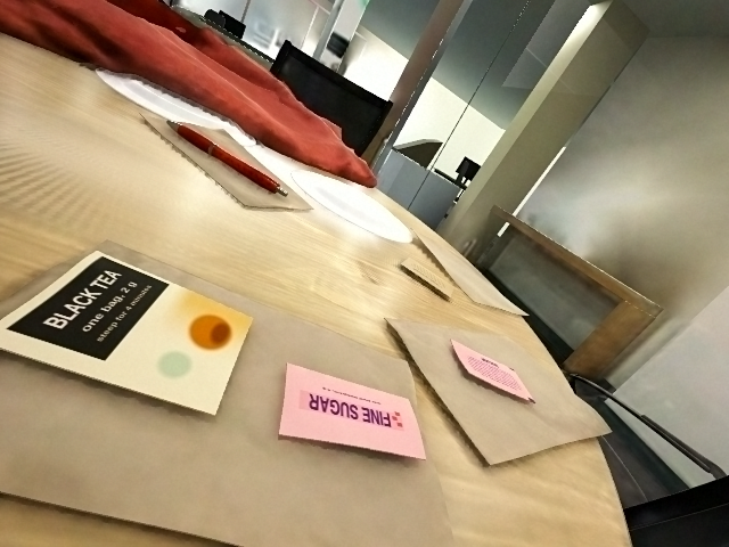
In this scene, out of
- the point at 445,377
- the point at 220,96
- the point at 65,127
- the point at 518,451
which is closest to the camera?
the point at 518,451

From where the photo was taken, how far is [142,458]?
0.298 ft

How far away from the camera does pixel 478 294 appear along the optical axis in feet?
1.337

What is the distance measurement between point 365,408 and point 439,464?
42 millimetres

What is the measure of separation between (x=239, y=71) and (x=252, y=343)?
583 mm

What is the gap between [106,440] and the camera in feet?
0.294

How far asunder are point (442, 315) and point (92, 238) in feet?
0.809

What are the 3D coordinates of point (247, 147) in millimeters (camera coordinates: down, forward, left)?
(-167, 457, 155)

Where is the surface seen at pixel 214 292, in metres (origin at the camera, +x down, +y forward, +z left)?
(0.009, 0.163, 0.071)

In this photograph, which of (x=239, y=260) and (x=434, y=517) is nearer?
(x=434, y=517)

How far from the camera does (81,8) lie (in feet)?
1.165

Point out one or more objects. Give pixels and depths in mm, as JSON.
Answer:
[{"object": "small tea bag", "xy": [193, 339], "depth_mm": 128}, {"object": "red cloth", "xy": [277, 112], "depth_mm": 563}, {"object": "pink paper sugar packet", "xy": [475, 365], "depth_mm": 231}, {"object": "white plate", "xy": [313, 186], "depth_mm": 435}, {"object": "red pen", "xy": [186, 131], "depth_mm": 330}]

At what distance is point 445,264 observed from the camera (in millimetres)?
444

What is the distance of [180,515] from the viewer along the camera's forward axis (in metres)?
0.085

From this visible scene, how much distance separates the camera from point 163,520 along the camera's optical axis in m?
0.083

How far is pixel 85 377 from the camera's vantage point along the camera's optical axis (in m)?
0.103

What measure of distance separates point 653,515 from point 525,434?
1.127ft

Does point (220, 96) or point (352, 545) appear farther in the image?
point (220, 96)
